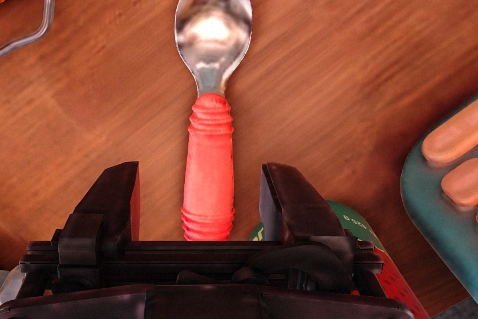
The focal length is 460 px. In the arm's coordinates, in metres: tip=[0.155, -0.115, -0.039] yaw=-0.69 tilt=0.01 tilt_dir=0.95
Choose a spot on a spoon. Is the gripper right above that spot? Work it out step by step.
Spoon: pixel (214, 23)
Going straight down, the gripper lands at: (196, 157)
Error right in the image ≈ 0.006 m
Error up in the image ≈ 0.054 m
Image right, in the arm's axes = (cos(yaw), sin(yaw)) = (cos(-0.69), sin(-0.69)) = (0.771, -0.637)
Image up, in the arm's axes = (-sin(yaw), cos(yaw)) = (0.637, 0.771)
Move = error right × image right + error up × image up = 0.006 × (0.771, -0.637) + 0.054 × (0.637, 0.771) = (0.039, 0.038) m
New position = tip + move = (0.155, -0.115) + (0.039, 0.038) = (0.194, -0.077) m
Length of the move = √(0.039² + 0.038²) = 0.054 m
Lined up (within 0.02 m)? 0.054 ≥ 0.02, so no
